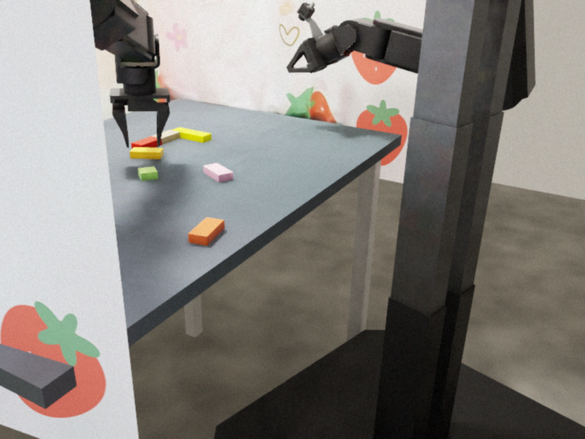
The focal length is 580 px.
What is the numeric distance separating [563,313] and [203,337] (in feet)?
4.09

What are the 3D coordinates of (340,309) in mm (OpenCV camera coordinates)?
(166, 313, 2021)

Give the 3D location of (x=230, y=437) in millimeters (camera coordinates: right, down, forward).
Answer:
(-122, 428, 1137)

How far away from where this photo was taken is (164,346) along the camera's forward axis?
5.921 ft

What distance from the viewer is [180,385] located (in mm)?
1644

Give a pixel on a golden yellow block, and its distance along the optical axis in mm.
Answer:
[149,155], 1153 mm

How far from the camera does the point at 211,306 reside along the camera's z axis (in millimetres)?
2019

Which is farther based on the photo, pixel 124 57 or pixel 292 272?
pixel 292 272

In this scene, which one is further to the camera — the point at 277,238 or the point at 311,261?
the point at 277,238

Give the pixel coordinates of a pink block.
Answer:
(222, 174)

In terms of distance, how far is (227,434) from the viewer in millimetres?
1144

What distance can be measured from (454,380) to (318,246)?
1.40m

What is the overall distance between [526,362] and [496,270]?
585 millimetres

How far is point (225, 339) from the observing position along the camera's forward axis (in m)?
1.84

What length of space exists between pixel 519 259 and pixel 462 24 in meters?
1.84

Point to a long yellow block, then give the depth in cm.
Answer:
[183,135], 128.5 cm

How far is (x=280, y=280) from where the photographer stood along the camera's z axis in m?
2.19

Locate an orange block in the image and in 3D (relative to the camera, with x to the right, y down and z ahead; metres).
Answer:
(208,224), at (-0.123, 0.007, 0.848)

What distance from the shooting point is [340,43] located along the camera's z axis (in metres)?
1.19

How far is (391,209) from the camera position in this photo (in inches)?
111.49
